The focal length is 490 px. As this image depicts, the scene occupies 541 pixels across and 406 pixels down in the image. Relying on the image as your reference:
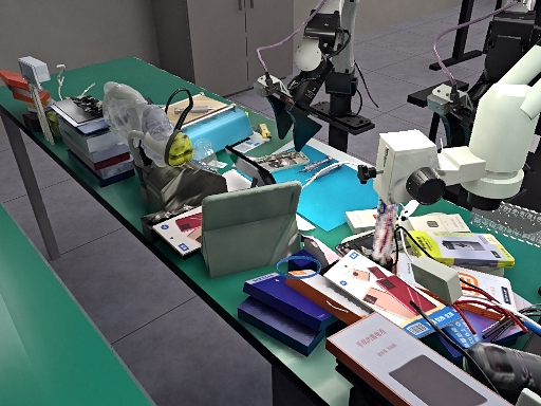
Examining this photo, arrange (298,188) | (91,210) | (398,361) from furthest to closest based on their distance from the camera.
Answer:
(91,210) > (298,188) > (398,361)

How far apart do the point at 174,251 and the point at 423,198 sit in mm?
472

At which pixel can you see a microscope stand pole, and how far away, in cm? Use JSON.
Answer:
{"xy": [386, 228], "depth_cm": 80.0}

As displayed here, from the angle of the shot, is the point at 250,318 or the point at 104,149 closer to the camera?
the point at 250,318

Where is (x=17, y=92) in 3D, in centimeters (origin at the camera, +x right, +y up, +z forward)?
(-72.6, 31.7, 141.5)

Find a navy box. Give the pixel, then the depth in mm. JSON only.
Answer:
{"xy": [310, 315], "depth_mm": 736}

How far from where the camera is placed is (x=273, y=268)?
0.909 meters

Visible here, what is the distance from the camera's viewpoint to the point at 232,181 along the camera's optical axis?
1167 mm

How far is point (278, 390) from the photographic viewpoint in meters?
1.210

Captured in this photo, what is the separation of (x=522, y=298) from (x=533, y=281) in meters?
0.089

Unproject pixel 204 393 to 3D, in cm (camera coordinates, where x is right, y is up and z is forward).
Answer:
(-20.6, -59.5, 153.8)

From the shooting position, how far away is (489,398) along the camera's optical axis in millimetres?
561

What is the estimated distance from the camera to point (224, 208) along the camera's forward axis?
830mm

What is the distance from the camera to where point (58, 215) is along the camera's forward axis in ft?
7.778

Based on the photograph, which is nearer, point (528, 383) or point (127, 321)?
point (528, 383)

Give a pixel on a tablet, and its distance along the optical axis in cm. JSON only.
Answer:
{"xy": [271, 234], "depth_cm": 90.0}

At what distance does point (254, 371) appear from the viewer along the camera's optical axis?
5.261ft

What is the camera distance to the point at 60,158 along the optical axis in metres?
1.283

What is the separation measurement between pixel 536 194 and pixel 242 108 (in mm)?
976

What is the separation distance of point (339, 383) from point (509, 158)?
418 mm
